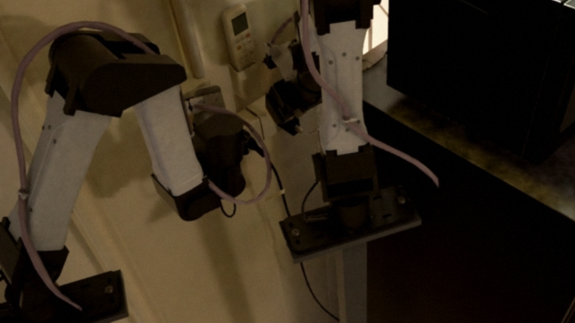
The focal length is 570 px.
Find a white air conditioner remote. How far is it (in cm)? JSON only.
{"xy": [232, 16], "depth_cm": 97.1}
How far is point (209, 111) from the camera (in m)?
0.909
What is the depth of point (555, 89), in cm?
72.6
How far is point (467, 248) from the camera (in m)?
1.023
